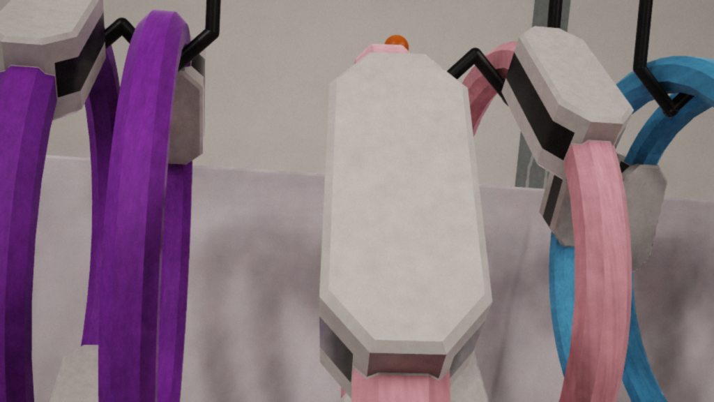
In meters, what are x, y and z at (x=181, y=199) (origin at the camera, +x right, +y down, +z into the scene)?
(-0.128, -0.001, 0.528)

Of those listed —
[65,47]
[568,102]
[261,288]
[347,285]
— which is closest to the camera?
[347,285]

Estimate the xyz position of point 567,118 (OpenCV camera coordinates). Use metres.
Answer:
(0.098, -0.038, 0.334)

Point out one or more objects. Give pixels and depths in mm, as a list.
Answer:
- rack [657,88]: 455 mm
- purple ring [148,100]: 302 mm
- light pink ring [392,151]: 181 mm

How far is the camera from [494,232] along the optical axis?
68.9cm

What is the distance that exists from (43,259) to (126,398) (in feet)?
1.262

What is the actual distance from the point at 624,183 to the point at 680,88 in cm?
14.3

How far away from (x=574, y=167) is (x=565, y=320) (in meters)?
0.278

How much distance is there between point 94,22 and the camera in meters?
0.349

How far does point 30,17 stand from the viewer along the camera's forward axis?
0.319m

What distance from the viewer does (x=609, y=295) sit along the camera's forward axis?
1.031 feet

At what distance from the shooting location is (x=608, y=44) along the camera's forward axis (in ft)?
3.051

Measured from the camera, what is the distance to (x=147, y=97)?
0.993 ft

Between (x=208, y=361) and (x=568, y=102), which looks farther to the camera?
(x=208, y=361)

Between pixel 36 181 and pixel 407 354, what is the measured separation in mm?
199

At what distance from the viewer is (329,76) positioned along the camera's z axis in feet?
2.869

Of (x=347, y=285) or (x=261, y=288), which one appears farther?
(x=261, y=288)

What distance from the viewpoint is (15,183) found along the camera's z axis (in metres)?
0.278
